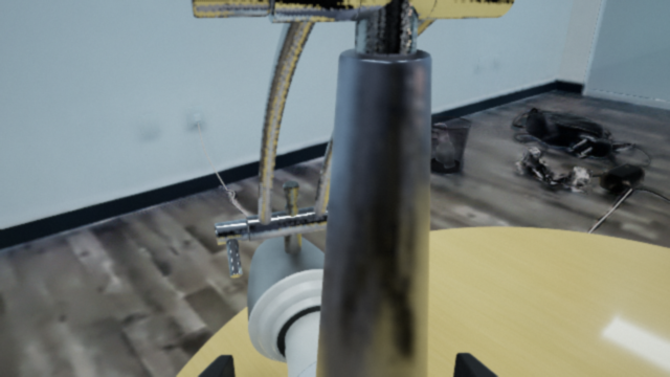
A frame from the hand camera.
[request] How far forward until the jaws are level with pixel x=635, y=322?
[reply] 21.1 cm
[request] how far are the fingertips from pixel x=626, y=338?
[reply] 33.4 cm
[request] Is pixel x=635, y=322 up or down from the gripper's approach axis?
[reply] down
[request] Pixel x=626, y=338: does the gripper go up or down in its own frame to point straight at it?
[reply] down
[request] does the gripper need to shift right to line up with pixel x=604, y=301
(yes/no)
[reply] yes
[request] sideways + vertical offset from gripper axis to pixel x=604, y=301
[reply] 23.0 cm right; 15.8 cm down
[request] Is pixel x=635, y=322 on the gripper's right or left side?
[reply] right
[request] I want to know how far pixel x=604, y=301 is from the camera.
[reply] 39.1 cm
